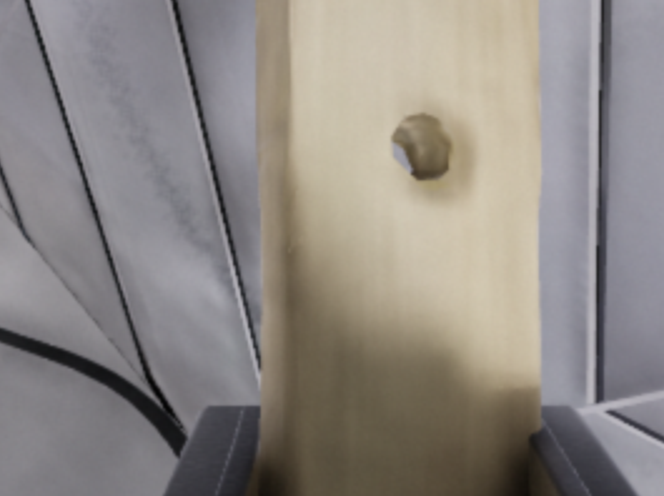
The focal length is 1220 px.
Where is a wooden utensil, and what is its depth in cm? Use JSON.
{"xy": [427, 336], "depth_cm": 9.5}
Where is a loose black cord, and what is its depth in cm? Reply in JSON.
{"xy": [23, 341], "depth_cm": 34.9}
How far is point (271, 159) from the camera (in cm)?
9.8
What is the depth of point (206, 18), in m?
0.26
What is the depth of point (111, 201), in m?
0.34
